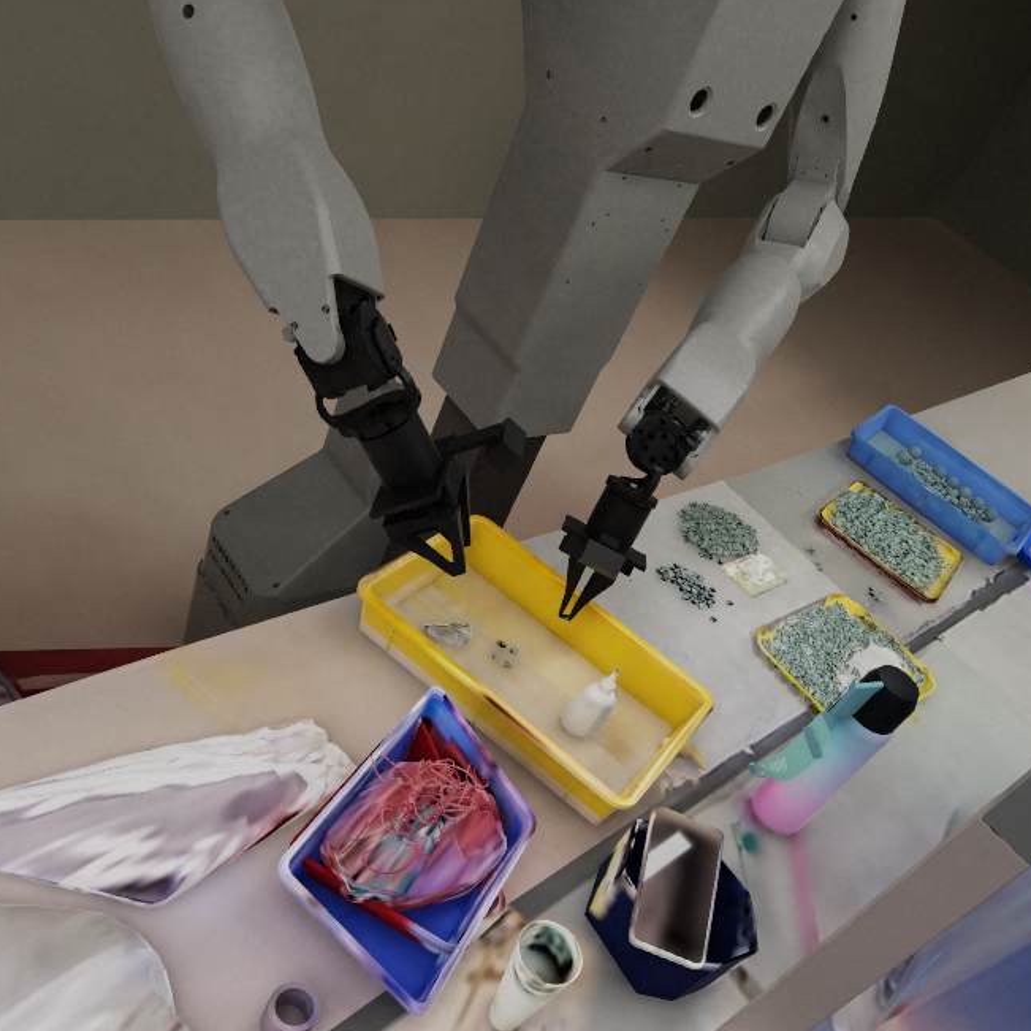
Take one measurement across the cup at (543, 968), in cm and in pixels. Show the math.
True size ≈ 8.6 cm
Endpoints: (523, 1021), (560, 925)
Size in pixels = √((560 − 523)² + (1021 − 925)²) = 103 px
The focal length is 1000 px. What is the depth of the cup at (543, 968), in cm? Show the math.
Depth = focal length × true size ÷ size in pixels = 1000 × 8.6 ÷ 103 = 83.5 cm
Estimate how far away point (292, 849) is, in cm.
82.0
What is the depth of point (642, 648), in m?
1.182
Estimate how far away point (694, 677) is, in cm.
128.7
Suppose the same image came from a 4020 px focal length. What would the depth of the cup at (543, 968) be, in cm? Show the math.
Depth = focal length × true size ÷ size in pixels = 4020 × 8.6 ÷ 103 = 335.7 cm
